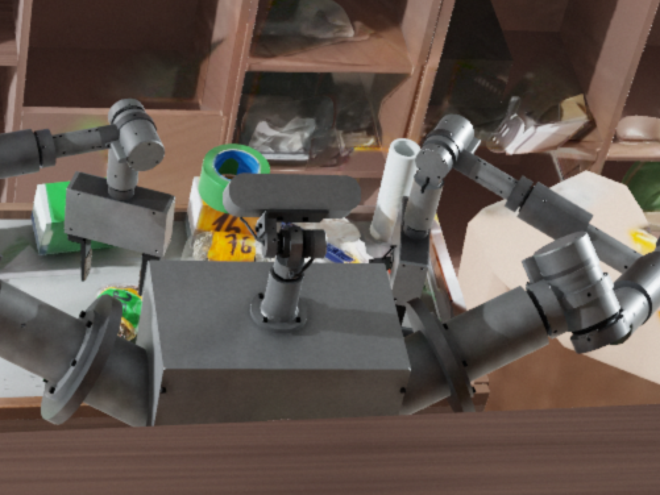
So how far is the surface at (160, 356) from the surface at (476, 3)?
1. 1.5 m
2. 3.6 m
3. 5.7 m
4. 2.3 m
4. 2.3 m
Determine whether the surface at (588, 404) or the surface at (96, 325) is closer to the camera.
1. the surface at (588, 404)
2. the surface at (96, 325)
2. the surface at (96, 325)
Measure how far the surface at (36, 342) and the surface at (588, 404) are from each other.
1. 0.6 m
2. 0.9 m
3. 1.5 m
3. 1.5 m
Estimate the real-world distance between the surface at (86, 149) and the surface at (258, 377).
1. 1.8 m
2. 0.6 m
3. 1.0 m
2. 0.6 m
